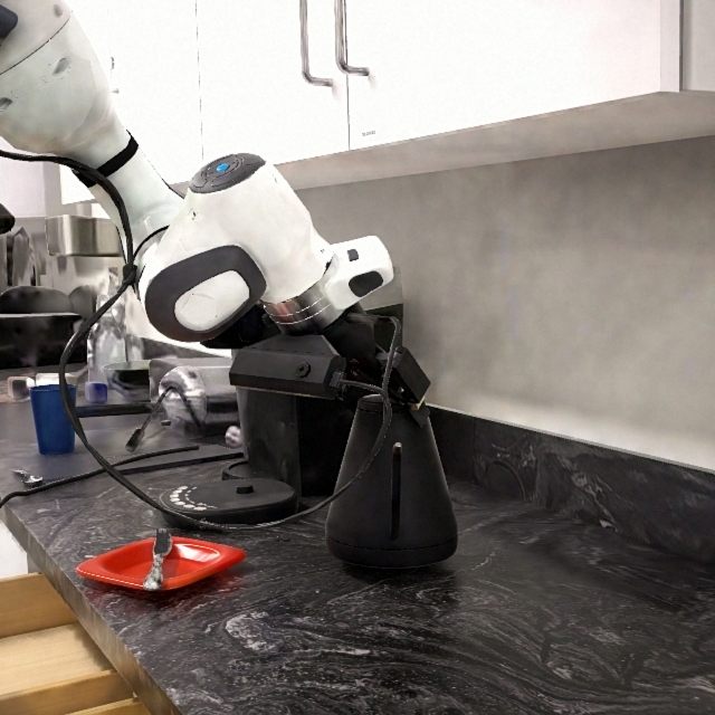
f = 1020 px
farther from viewpoint the spot at x=366, y=62 vs the cable at x=6, y=498	cable at x=6, y=498
the spot at x=622, y=579/the spot at x=525, y=521 farther from lens	spot at x=525, y=521
3D dist the spot at x=145, y=631 to the cable at x=6, y=498 (centimeters)	56.9
the spot at x=145, y=631 depth estimate (centimeters)	95.1
the spot at x=612, y=450 to the spot at x=541, y=236 straight line (centimeters)	29.6
the spot at x=371, y=562 z distance from camera (centimeters)	105.7
the spot at x=612, y=450 depth (centimeters)	121.4
